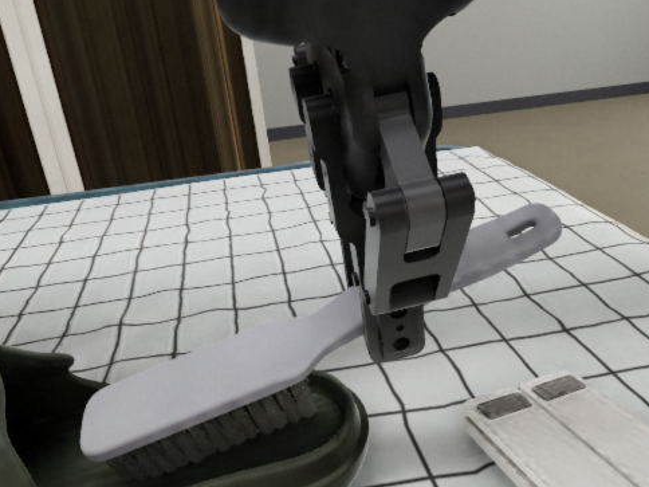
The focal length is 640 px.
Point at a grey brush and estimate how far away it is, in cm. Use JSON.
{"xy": [168, 408], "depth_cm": 25.1}
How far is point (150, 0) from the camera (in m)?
0.926
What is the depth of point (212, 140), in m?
1.052
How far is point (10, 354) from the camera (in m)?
0.251
